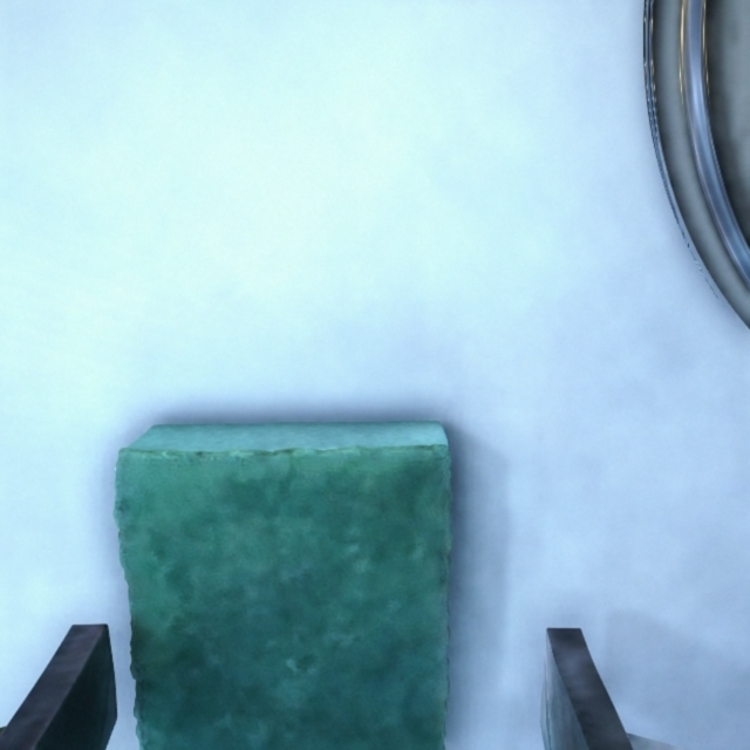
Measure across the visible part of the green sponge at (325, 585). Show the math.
True span ≈ 6.0 cm
Edge pixels: (128, 585), (449, 585)
Apparent span = 449 - 128 = 321 px
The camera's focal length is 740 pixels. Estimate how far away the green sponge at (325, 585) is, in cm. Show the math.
Distance = focal length * true span / apparent span = 740 * 6.0 / 321 = 13.8 cm
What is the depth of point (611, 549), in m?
0.159
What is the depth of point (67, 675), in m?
0.122
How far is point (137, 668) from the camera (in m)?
0.142
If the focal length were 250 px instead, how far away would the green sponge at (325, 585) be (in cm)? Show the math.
Distance = focal length * true span / apparent span = 250 * 6.0 / 321 = 4.7 cm
